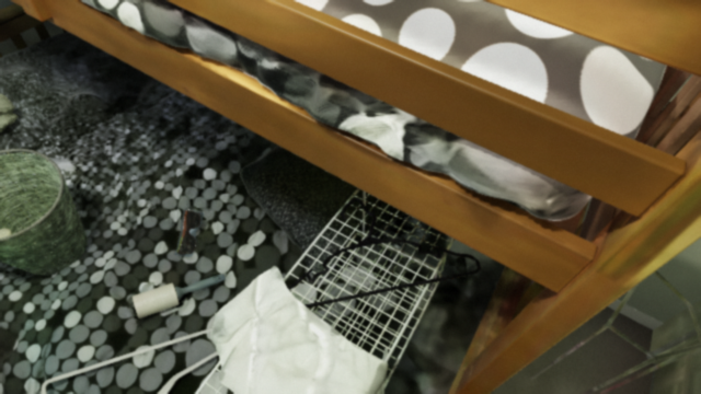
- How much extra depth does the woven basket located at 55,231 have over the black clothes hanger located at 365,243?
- 15.4 cm.
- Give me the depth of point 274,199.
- 128.8 cm.
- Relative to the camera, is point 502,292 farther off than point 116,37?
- Yes.
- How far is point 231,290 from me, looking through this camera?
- 119.0 cm.
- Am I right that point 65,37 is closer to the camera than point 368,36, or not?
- No.
